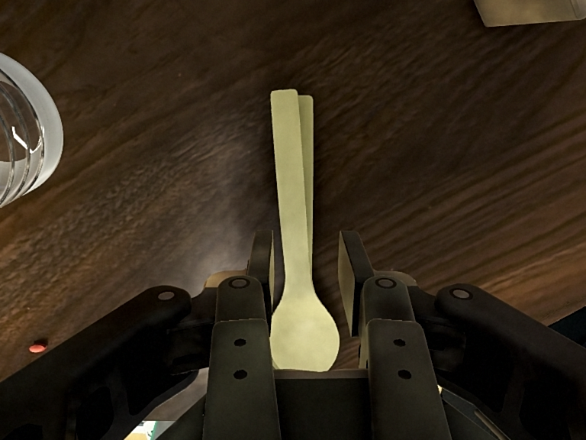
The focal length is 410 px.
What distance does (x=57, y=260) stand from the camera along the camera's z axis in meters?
0.21

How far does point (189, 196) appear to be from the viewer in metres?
0.20

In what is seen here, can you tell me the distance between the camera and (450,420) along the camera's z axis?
73 millimetres

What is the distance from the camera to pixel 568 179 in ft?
0.64

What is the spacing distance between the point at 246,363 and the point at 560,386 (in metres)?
0.06

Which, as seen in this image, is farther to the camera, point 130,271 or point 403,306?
point 130,271

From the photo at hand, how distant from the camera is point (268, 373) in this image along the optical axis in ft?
0.25

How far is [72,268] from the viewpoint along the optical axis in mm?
214

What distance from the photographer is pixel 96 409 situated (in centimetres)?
9.4

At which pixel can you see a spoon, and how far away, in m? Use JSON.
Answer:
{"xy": [298, 320], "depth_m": 0.220}

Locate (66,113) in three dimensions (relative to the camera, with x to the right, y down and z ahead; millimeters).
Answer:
(-100, -47, 183)

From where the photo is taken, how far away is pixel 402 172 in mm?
194

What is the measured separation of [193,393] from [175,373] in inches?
6.15

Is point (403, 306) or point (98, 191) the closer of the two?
point (403, 306)

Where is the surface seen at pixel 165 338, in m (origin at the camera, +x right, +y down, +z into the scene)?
(-0.032, 0.030, 0.103)

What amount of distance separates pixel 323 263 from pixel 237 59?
10.5cm

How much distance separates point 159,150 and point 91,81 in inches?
1.54
